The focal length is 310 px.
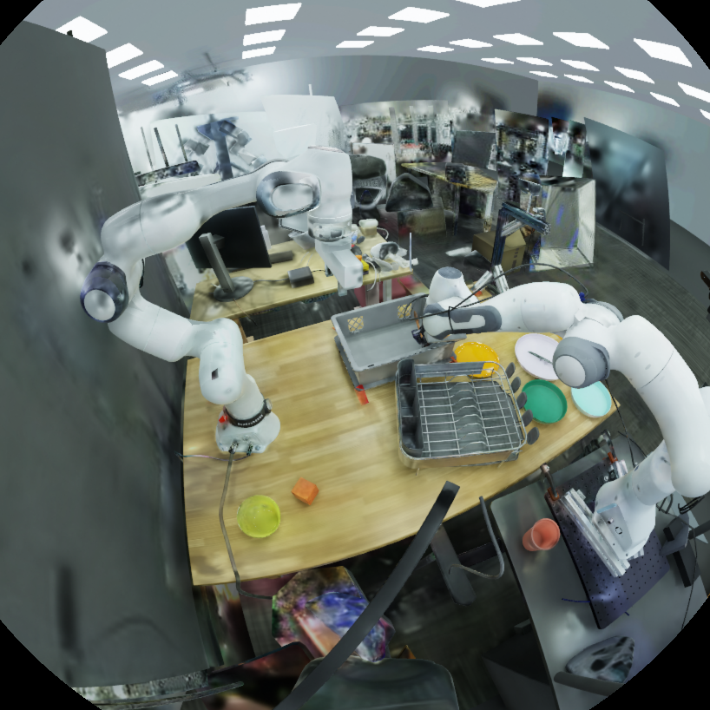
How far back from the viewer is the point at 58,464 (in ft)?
1.344

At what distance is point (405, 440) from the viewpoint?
0.853 metres

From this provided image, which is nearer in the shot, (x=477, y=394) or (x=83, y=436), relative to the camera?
(x=83, y=436)

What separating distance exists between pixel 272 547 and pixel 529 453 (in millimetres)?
789

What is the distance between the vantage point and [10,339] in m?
0.338

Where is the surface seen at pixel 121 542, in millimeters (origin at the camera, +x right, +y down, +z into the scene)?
(-568, 481, 513)

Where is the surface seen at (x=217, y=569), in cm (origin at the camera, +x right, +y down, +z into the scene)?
(-36.2, 58.9, 64.1)

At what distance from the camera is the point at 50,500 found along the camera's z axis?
1.142ft

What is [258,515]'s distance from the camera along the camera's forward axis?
759mm

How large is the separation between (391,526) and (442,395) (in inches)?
17.49

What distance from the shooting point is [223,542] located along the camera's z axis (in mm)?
700

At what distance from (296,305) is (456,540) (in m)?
2.132

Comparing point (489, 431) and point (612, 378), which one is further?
point (612, 378)

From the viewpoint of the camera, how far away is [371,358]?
1142mm

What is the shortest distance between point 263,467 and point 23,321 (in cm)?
76.0

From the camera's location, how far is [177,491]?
929 millimetres

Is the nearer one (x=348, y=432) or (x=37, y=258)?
(x=37, y=258)
